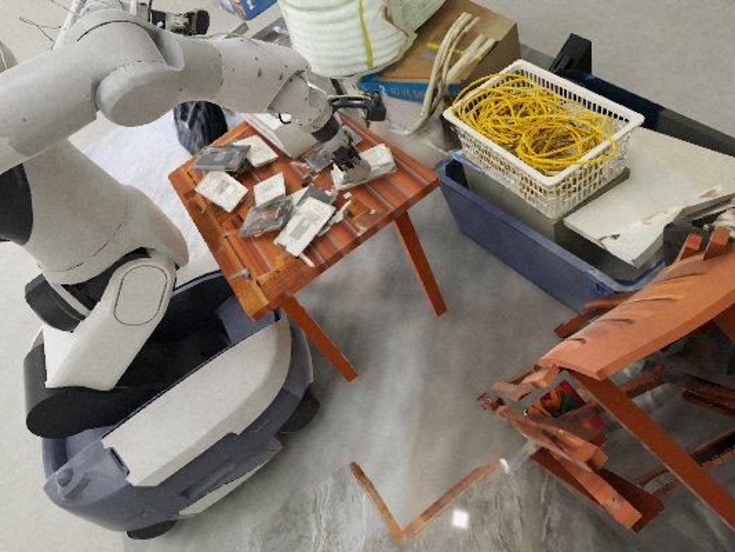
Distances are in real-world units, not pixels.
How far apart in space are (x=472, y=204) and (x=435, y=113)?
0.394 m

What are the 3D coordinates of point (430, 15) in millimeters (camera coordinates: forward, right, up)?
(1533, 195, 810)

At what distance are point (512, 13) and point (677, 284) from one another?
1.928m

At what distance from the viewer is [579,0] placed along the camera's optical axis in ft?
6.737

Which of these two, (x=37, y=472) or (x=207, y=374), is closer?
(x=207, y=374)

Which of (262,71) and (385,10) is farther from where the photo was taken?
(385,10)

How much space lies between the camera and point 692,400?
3.021 feet

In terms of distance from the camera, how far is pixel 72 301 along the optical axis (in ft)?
3.269

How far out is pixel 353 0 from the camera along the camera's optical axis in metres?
1.372

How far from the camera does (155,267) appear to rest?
1004 millimetres

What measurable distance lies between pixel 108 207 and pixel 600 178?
3.471ft

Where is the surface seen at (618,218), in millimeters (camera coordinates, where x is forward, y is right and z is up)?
(1105, 557, 127)

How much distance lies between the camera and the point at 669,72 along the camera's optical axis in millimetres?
1665

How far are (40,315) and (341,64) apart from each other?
3.594ft

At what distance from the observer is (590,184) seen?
1.109 m

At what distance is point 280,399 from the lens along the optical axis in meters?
1.204

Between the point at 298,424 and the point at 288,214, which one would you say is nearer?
the point at 288,214
